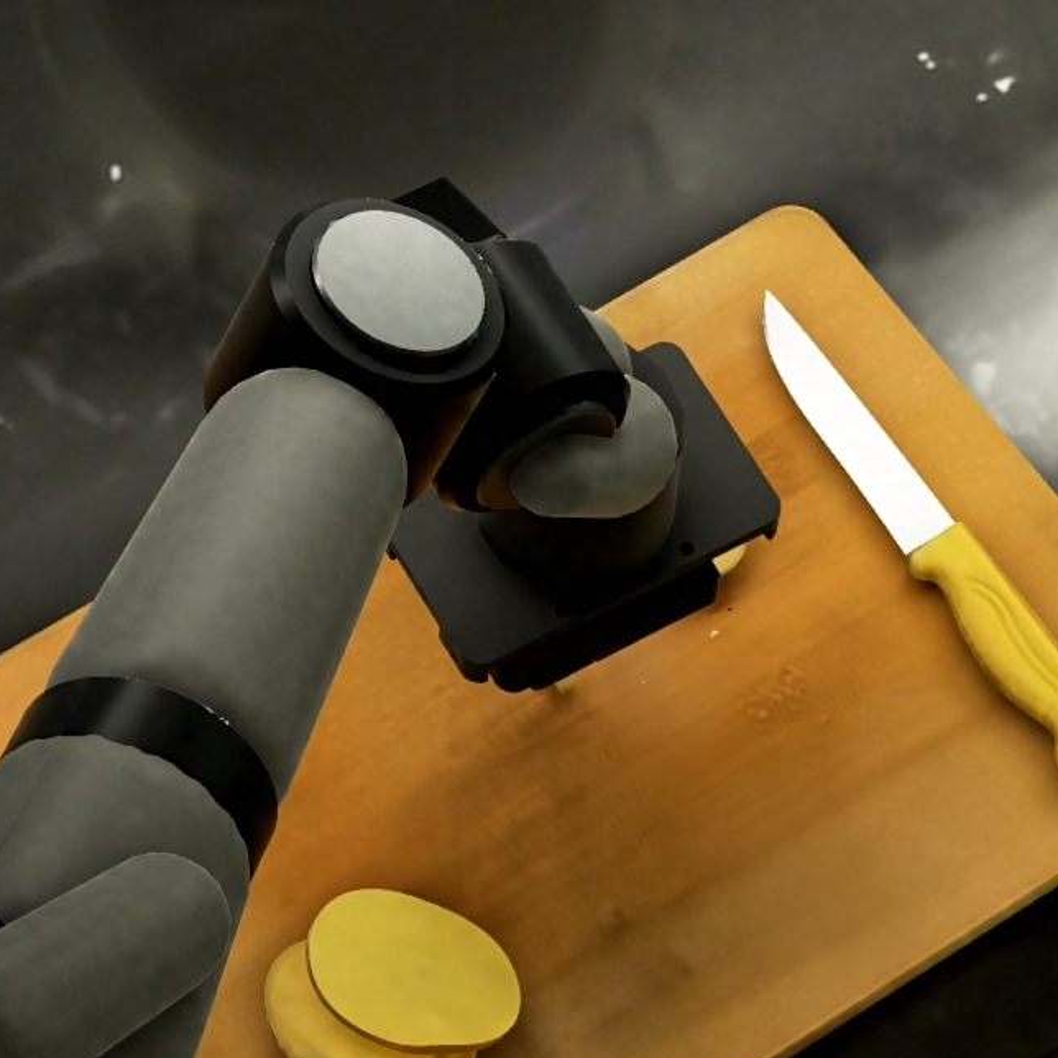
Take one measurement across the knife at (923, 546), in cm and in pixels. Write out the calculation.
True span ≈ 2.1 cm
Endpoints: (903, 562), (956, 522)
Span in the image = √((956 − 903)² + (562 − 522)²) = 66 px
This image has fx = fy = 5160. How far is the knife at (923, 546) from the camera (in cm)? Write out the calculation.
Depth = focal length × true span / span in the image = 5160 × 2.1 / 66 = 164.2 cm
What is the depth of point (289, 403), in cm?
124.8
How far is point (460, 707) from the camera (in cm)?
154.3
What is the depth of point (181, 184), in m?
1.641
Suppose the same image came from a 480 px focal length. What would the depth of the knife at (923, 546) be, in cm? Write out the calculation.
Depth = focal length × true span / span in the image = 480 × 2.1 / 66 = 15.3 cm
